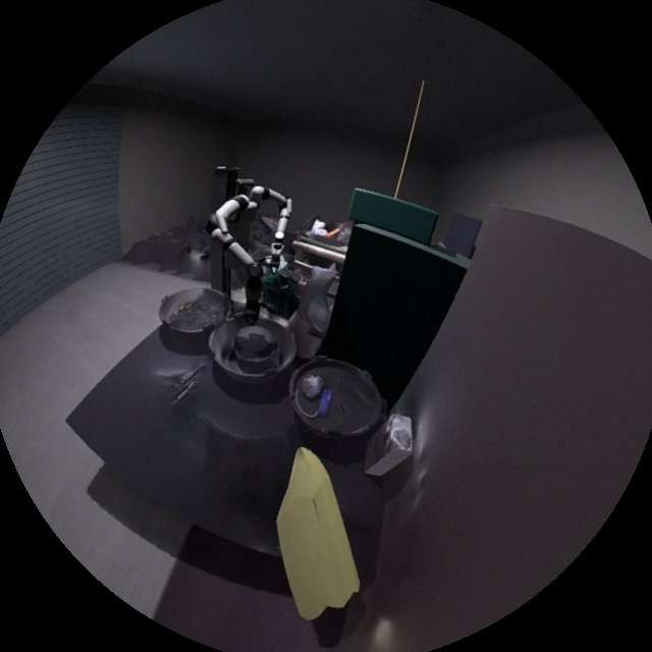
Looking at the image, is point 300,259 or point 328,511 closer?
point 328,511

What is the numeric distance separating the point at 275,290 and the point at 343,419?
1389mm

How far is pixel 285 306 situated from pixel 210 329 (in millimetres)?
1037

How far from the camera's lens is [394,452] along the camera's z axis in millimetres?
636

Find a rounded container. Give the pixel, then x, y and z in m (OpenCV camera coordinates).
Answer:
(262, 351), at (-0.291, 0.119, 1.046)

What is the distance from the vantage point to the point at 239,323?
1.124 metres

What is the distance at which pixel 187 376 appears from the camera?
882 millimetres

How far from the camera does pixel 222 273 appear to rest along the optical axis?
4.644 feet

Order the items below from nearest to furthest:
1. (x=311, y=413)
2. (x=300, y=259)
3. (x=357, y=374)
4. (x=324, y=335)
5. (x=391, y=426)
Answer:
(x=391, y=426)
(x=311, y=413)
(x=357, y=374)
(x=324, y=335)
(x=300, y=259)

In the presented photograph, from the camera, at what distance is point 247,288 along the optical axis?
3.082 ft

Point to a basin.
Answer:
[305,369]

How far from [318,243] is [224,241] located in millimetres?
1331

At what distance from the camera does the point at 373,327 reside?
1.019 m

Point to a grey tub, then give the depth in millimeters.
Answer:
(165, 308), 1047 millimeters

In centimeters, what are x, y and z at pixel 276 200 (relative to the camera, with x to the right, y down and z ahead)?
(-32.9, -83.8, 139.2)

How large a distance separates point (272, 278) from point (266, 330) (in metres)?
1.083

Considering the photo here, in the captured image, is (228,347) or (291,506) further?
(228,347)

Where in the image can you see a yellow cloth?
(309,500)

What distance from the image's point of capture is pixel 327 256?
3.820 feet

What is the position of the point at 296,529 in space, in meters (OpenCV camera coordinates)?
(-0.076, 0.529, 0.449)

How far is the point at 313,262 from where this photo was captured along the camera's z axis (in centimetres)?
234.6
